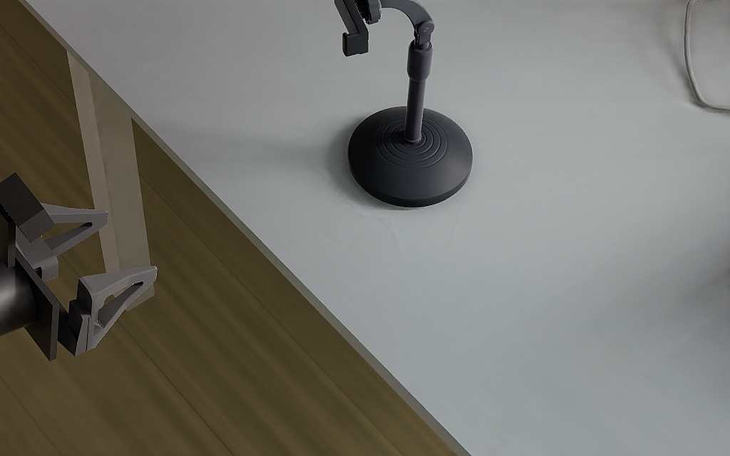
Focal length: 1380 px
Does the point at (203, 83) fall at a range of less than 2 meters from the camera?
yes

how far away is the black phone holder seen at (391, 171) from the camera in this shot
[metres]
1.22

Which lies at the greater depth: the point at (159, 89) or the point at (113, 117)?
point at (113, 117)

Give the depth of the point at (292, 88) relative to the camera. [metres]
1.31

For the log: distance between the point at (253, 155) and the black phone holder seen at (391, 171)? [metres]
0.13

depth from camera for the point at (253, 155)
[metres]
1.25

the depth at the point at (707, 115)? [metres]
1.31

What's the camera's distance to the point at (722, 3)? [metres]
1.41

